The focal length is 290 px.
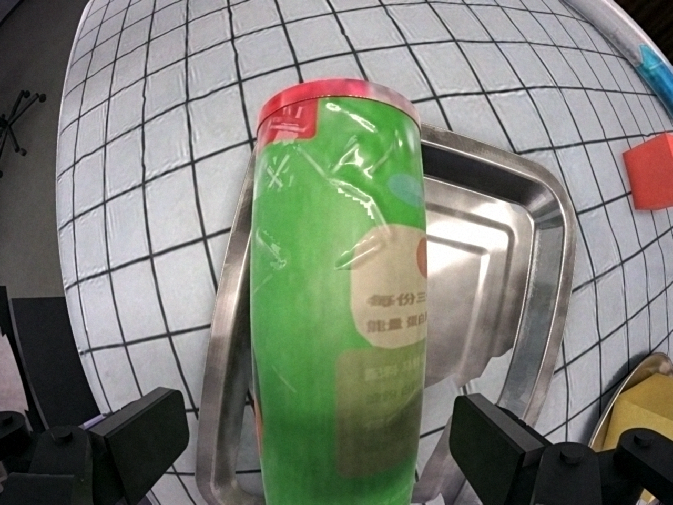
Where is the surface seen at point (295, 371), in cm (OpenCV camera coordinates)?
(-1.2, 3.4, 7.9)

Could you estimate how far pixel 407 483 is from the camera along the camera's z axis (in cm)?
8.4

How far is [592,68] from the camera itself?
15.8 centimetres

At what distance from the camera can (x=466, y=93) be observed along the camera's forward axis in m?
0.154

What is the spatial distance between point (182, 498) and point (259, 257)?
193mm

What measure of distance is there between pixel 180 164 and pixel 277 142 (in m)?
0.100

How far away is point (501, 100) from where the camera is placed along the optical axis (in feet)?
0.506

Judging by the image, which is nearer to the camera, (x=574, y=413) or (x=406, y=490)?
(x=406, y=490)

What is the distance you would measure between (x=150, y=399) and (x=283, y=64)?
0.611ft

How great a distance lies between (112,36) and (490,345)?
403mm

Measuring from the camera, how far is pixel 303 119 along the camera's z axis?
0.085 meters

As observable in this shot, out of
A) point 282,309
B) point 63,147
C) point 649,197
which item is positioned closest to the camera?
point 282,309

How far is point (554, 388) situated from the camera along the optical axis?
0.137 meters

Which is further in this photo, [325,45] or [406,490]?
[325,45]

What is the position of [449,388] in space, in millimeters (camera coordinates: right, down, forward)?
(61, 74, 140)

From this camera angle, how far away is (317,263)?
8.0 cm

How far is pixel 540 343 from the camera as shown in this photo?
0.421ft
